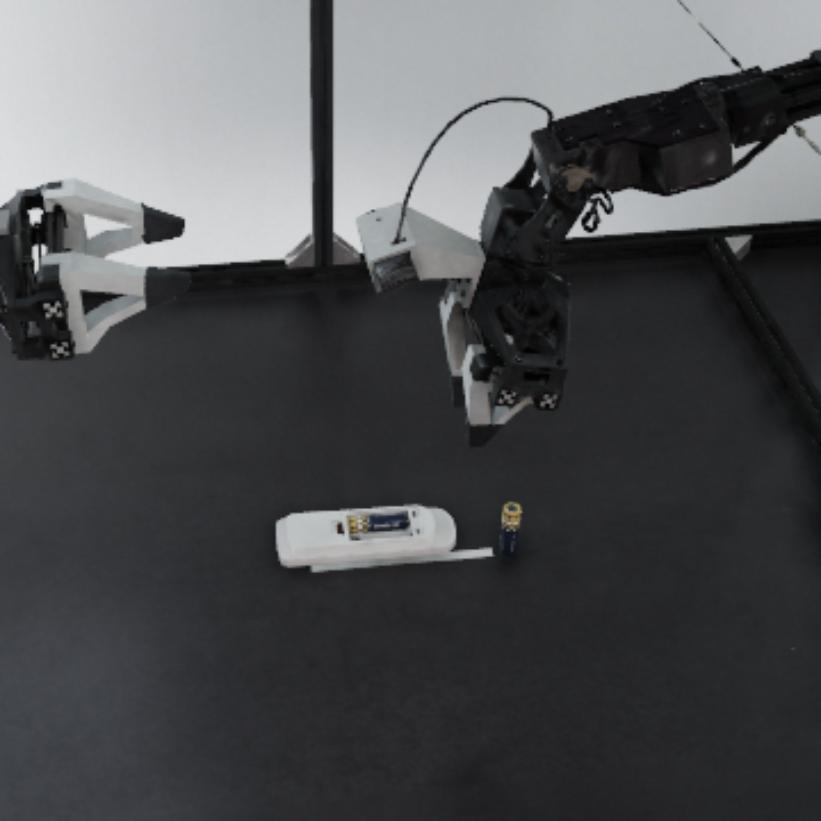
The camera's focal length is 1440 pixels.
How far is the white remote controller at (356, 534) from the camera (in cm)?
118.4
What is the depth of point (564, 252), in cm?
148.7
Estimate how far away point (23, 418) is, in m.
1.327
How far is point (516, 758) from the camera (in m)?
1.024
